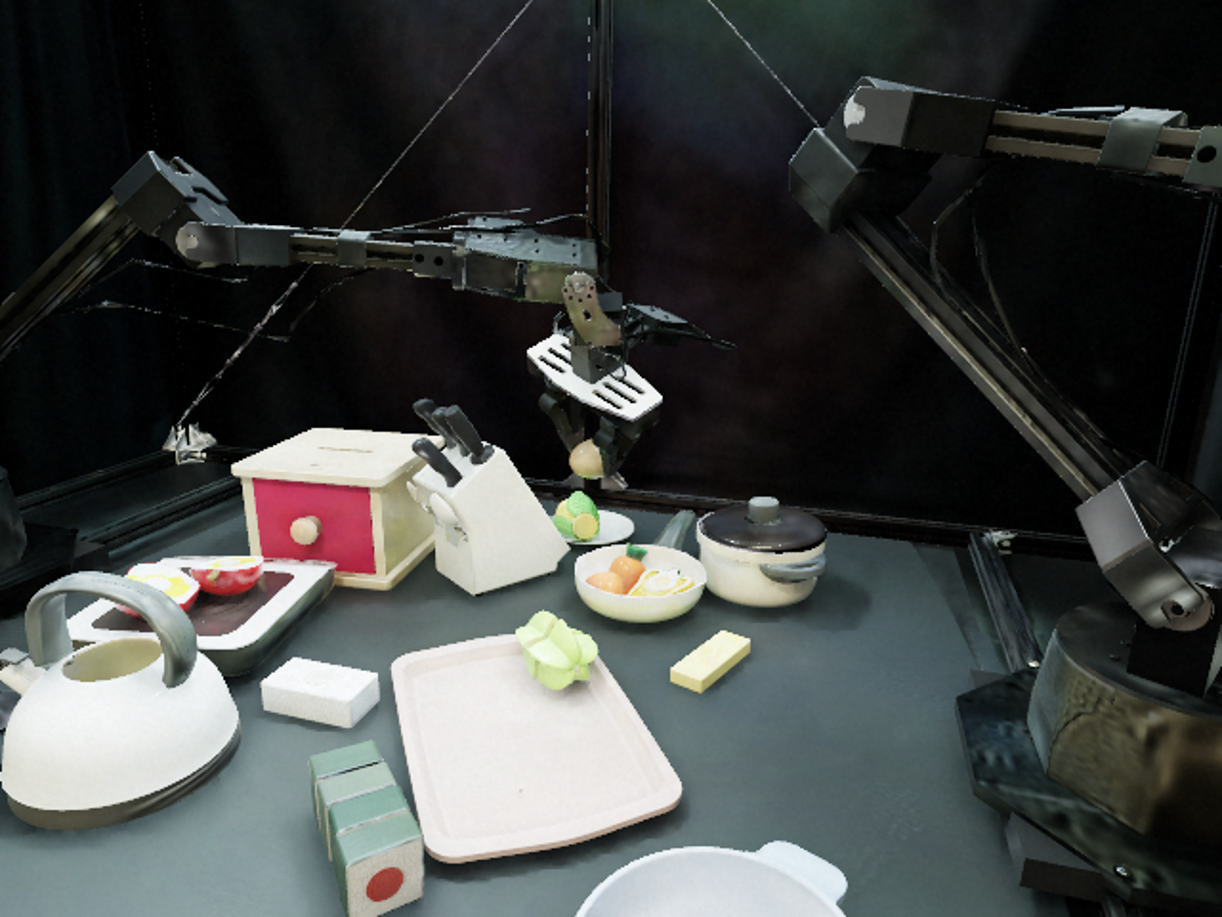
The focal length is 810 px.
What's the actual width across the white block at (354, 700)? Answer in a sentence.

To fit around the white block at (354, 700), the fingers should spread 42 mm.

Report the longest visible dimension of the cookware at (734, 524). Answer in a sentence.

Along its longest axis, the cookware at (734, 524) measures 111 mm.

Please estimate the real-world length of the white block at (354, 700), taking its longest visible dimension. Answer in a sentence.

The true length of the white block at (354, 700), not its pixel size, is 77 mm.

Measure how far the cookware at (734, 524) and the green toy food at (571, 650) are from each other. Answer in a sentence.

A straight line from the cookware at (734, 524) to the green toy food at (571, 650) would be 226 mm long.

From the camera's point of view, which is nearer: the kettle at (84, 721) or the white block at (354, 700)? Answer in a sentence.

Comparing the kettle at (84, 721) with the white block at (354, 700), the nearer to the camera is the kettle.

